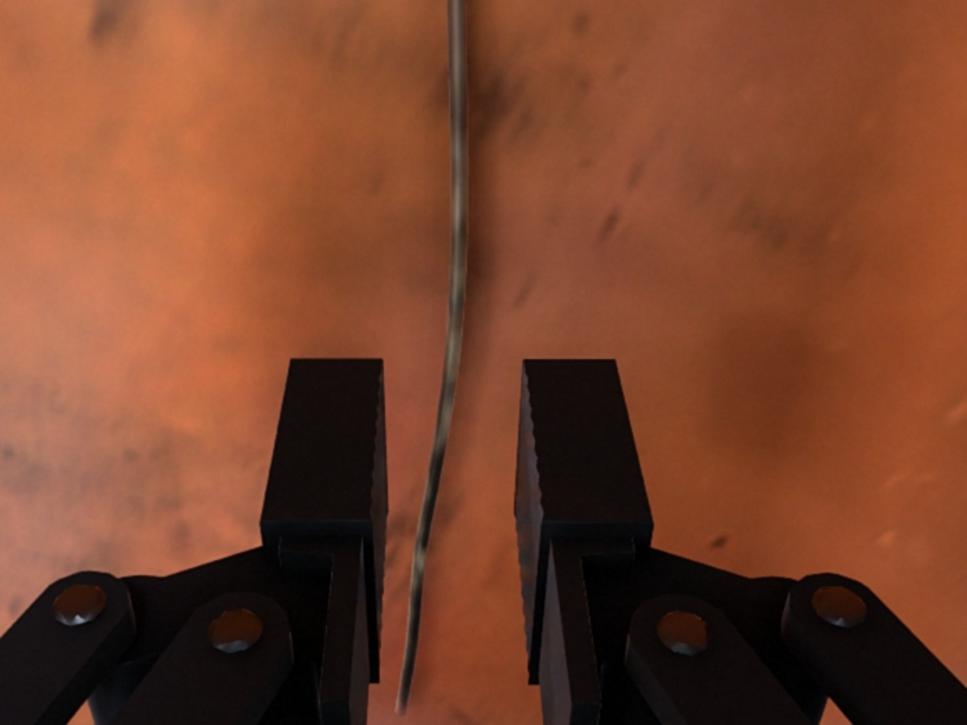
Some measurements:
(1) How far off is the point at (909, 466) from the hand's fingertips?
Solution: 79 mm
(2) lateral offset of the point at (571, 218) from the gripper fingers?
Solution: 14 mm right
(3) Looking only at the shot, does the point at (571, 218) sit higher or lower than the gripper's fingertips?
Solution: higher
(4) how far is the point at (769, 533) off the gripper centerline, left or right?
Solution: 46 mm right
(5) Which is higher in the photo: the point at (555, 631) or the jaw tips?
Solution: the jaw tips
